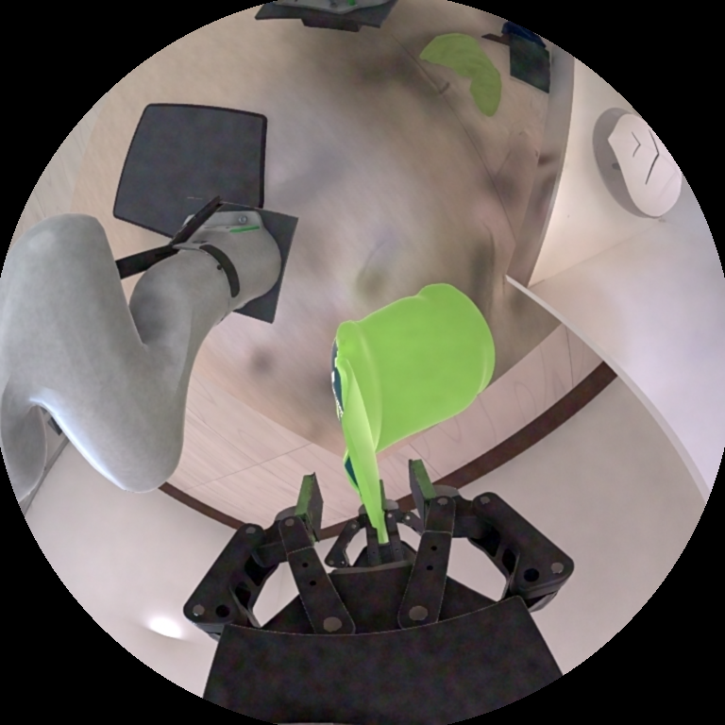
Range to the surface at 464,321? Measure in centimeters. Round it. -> 41 cm
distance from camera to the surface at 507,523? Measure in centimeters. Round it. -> 8 cm
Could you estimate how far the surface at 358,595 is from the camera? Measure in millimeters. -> 61 mm
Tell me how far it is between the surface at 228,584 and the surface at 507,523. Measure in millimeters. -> 111 mm
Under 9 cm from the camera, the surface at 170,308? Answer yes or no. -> no
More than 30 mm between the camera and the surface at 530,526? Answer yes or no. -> yes
